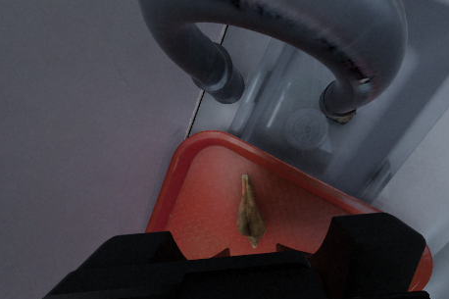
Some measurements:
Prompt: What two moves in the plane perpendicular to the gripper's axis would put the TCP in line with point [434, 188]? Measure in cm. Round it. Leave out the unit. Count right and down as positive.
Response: (19, -5)

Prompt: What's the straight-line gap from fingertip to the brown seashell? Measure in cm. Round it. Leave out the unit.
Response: 3

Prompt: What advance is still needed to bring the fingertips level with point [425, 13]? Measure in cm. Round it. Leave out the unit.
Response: 6

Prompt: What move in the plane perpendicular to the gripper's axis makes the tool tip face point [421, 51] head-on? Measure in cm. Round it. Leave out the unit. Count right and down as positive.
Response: (20, -19)

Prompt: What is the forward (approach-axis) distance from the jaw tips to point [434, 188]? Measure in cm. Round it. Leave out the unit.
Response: 2

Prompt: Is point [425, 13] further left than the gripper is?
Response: No.

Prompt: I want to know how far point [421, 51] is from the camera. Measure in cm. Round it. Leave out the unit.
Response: 17

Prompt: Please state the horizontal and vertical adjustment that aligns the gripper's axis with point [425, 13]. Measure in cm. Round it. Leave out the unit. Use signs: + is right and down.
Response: (17, -21)

